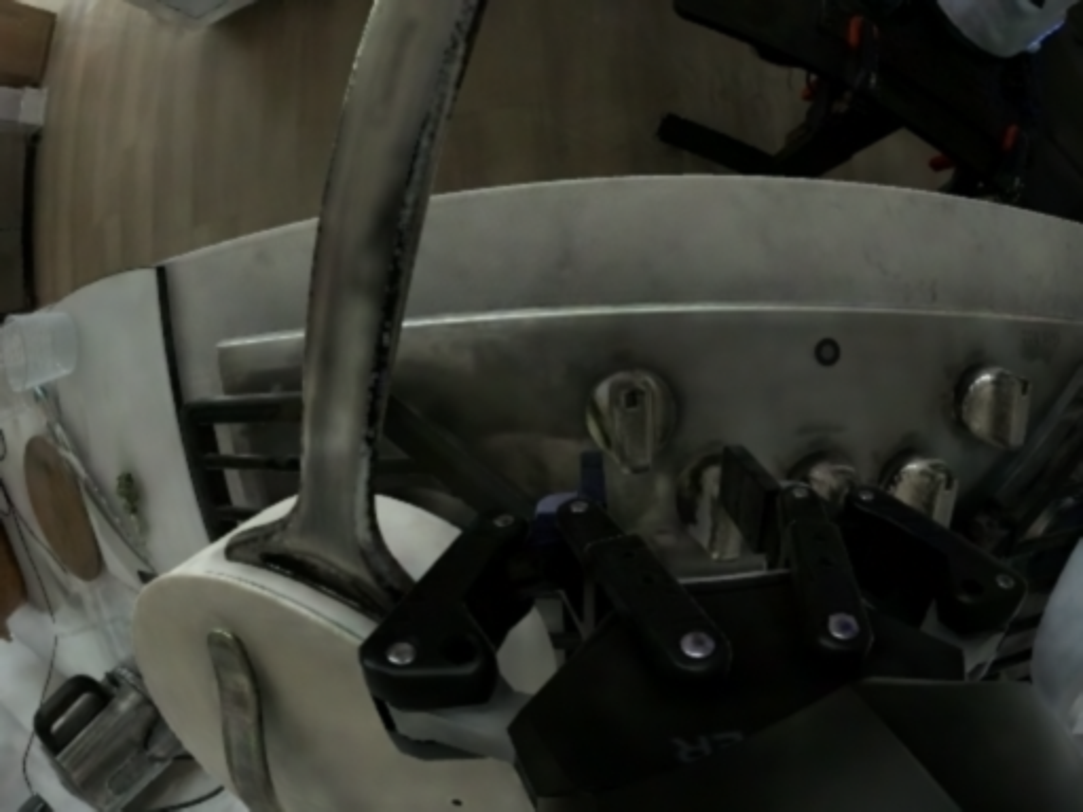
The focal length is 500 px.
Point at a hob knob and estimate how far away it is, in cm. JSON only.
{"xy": [625, 417], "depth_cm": 21.3}
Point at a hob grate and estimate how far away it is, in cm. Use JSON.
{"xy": [204, 455], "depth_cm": 26.5}
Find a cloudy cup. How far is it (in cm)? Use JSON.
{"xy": [30, 356], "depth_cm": 25.6}
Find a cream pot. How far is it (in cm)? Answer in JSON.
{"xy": [396, 91], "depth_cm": 8.5}
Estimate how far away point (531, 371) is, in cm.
26.0
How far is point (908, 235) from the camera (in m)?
0.217
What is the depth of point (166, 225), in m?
1.296
